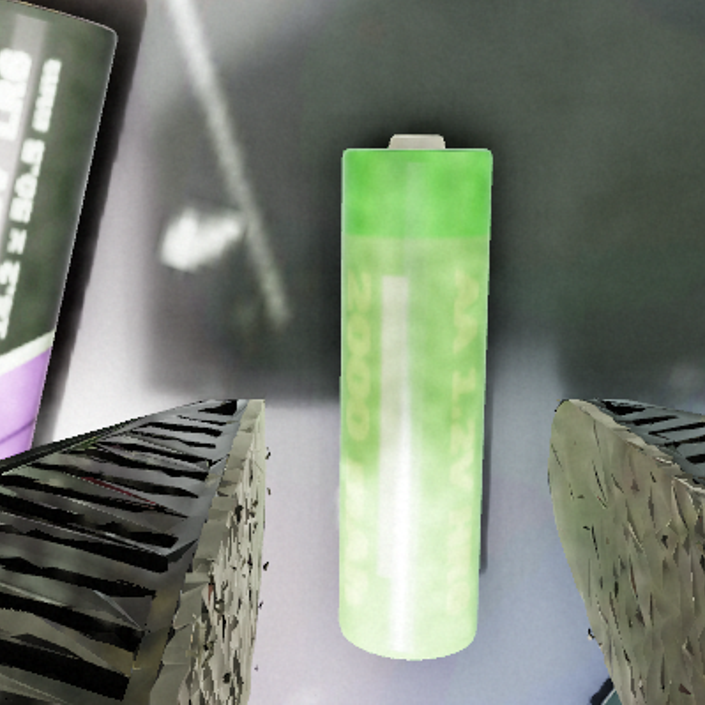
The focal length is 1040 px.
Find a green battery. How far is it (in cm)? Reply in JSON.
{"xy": [433, 322], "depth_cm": 9.5}
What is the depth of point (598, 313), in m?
0.110
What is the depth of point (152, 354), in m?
0.111
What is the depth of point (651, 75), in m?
0.105
